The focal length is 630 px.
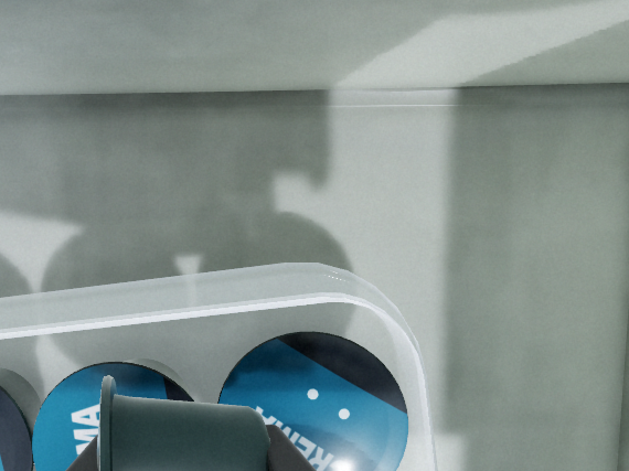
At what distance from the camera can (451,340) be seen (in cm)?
16.1

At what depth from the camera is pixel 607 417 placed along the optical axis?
165 millimetres

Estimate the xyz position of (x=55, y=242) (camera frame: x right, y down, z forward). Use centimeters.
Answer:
(-6.6, 0.2, 15.2)

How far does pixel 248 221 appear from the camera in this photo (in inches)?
6.07

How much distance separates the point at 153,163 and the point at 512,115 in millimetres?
84

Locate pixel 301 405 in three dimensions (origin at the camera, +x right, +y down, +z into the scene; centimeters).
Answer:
(-0.4, 3.4, 13.1)

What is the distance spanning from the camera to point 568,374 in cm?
16.3

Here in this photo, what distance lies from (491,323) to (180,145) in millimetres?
85

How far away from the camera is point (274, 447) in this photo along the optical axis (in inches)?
3.89

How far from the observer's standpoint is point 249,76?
13.2cm

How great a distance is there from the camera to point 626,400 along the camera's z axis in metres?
0.164

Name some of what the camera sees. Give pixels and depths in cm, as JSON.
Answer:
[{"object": "dark capsule", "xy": [174, 460], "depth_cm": 9.1}]

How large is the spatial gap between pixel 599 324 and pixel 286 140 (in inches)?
3.29

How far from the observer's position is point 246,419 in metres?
0.101

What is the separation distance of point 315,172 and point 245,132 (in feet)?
0.063
